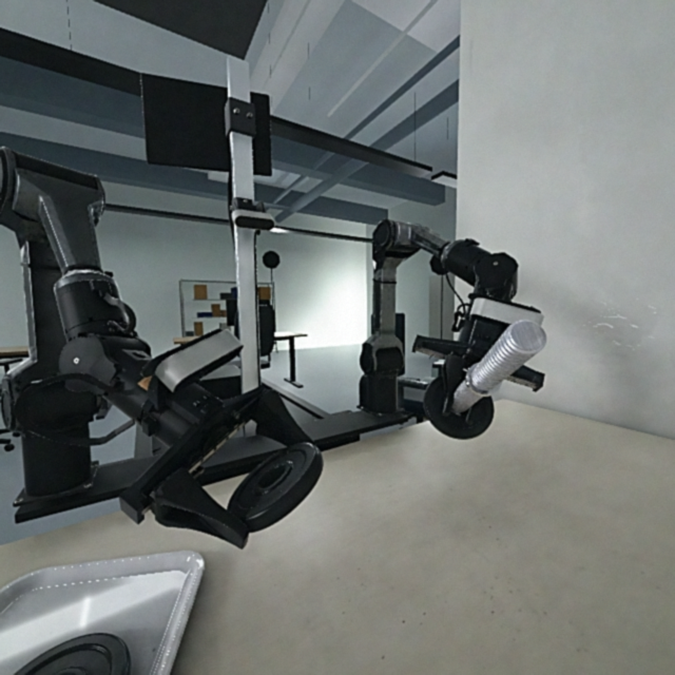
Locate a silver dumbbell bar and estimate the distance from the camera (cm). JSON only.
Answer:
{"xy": [522, 350], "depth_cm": 20.4}

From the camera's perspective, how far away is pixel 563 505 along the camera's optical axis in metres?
0.45

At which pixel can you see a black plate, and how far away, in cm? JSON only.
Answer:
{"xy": [282, 478], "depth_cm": 26.4}

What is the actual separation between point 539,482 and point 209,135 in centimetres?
88.1

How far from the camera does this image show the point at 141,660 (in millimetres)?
254

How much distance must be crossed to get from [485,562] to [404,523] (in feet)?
0.34

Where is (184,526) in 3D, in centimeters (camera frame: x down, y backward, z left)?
(14.9, -24.6, 12.1)

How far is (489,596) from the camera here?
311mm

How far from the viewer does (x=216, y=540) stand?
39.4cm

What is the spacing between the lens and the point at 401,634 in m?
0.28

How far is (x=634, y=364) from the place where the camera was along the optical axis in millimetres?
711

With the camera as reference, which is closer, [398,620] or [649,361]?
[398,620]

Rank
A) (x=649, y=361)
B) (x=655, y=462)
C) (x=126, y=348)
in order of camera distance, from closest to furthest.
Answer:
(x=126, y=348) → (x=655, y=462) → (x=649, y=361)

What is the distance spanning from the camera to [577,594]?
31.1cm

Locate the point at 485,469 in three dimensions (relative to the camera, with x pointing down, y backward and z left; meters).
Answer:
(0.235, -0.554, -0.263)

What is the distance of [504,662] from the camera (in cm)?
25.2

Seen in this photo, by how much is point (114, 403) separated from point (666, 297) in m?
0.99

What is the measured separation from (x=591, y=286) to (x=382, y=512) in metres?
0.75
